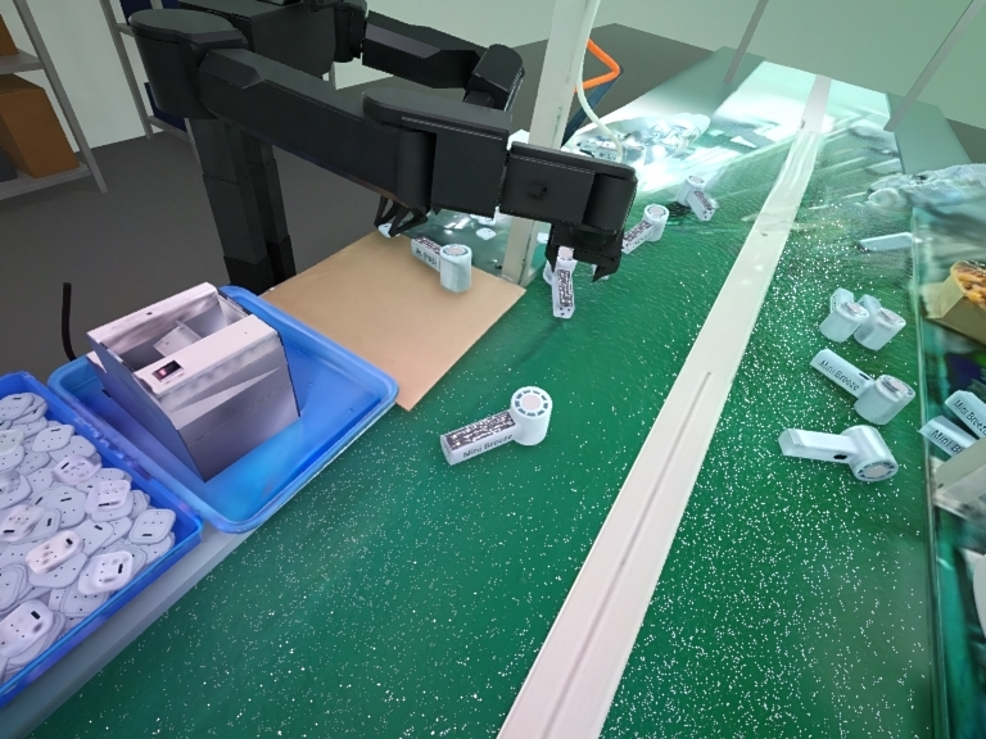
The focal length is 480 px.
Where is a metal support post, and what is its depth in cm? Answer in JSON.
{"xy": [551, 117], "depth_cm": 66.8}
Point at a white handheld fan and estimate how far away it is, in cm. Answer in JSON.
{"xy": [651, 213], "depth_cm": 106.4}
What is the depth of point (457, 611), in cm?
48.4
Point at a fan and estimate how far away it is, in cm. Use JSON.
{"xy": [867, 452], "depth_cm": 67.1}
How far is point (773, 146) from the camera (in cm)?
176.7
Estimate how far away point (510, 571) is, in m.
0.520
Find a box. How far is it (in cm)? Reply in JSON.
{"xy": [216, 382], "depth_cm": 45.7}
